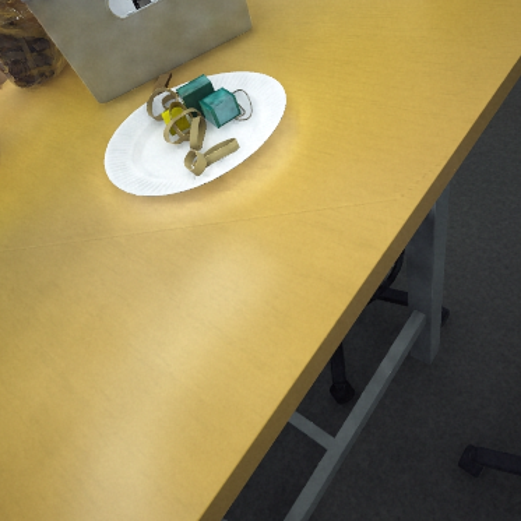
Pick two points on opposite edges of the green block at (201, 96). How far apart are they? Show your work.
Real span ≈ 4.0 cm
Endpoints: (185, 106), (214, 89)
Span in the image = √((214 − 185)² + (106 − 89)²) = 34 px
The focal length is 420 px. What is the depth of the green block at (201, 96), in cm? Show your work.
Distance = focal length × real span / span in the image = 420 × 4.0 / 34 = 49.4 cm
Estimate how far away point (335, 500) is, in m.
1.097
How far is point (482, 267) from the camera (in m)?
1.376
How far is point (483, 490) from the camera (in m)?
1.016
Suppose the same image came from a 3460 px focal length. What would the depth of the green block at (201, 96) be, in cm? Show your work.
Distance = focal length × real span / span in the image = 3460 × 4.0 / 34 = 407.1 cm
